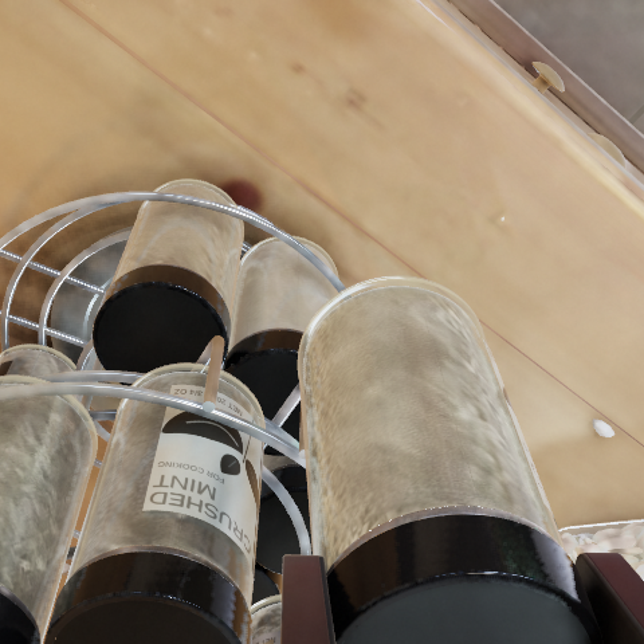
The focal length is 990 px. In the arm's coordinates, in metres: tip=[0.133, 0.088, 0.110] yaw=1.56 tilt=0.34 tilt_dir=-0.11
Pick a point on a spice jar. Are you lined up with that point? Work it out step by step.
Spice jar: at (383, 413)
Where the gripper would land: (408, 372)
Offset right in the picture ≈ -0.010 m
Offset up in the picture ≈ 0.023 m (as if seen from straight overhead; perspective puts the point's pixel below the landing spot)
Picture right, in the arm's axes = (cos(yaw), sin(yaw)) = (cos(1.56), sin(1.56)) = (0.011, 1.000)
Picture up, in the arm's axes = (-sin(yaw), cos(yaw)) = (-1.000, 0.011)
Move = offset right × picture right + offset up × picture up = -0.010 × (0.011, 1.000) + 0.023 × (-1.000, 0.011) = (-0.023, -0.010) m
New position = tip + move = (0.133, 0.088) + (-0.023, -0.010) = (0.110, 0.078) m
Length of the move = √((-0.023)² + (-0.010)²) = 0.025 m
Lined up (within 0.02 m)? 0.025 ≥ 0.02, so no
